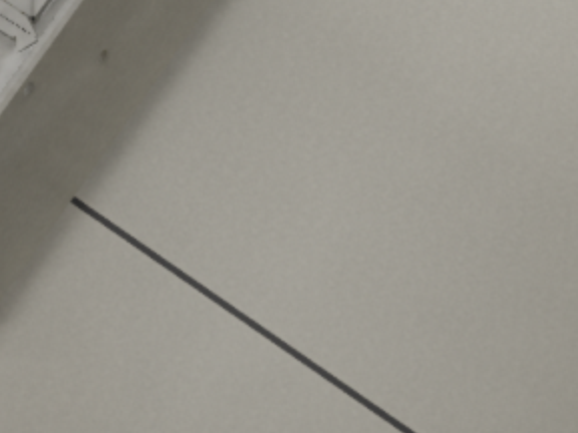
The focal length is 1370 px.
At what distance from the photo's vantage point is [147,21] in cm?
84.9

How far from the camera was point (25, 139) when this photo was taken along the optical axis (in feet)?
2.582

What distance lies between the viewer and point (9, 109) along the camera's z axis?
0.743m

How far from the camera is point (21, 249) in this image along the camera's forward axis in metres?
0.887

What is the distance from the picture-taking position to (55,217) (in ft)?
2.982
